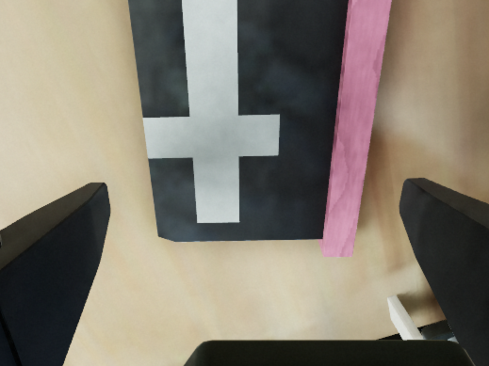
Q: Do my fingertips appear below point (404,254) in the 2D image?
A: No.
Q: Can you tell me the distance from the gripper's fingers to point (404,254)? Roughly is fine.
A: 8 cm.
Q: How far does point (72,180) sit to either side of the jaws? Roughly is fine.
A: Left by 6 cm.
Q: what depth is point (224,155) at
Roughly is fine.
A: 12 cm.
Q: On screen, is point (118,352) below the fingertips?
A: Yes.
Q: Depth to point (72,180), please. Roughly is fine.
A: 13 cm.
